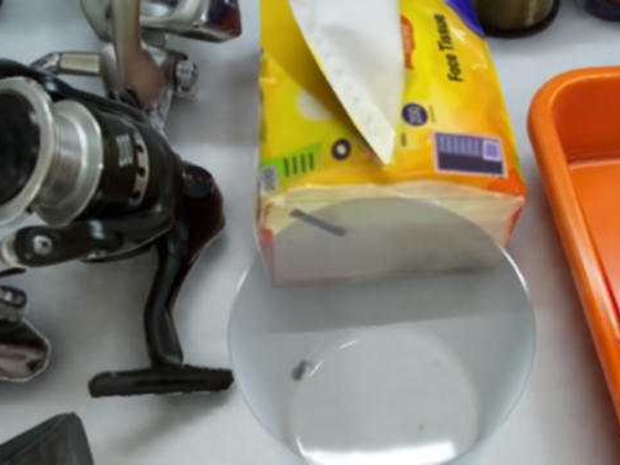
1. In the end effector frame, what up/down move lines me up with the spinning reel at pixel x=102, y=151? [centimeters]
Up: 0.7 centimeters
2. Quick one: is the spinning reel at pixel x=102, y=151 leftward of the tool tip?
Yes
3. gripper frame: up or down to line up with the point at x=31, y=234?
Down
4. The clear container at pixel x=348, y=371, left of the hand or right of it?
Left
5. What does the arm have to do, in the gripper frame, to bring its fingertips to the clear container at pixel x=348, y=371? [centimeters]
Left: 1.5 centimeters, down: 8.4 centimeters, forward: 12.5 centimeters
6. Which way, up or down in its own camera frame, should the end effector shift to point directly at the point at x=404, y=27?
Up
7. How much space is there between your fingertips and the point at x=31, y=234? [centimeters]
Approx. 15.9 centimeters
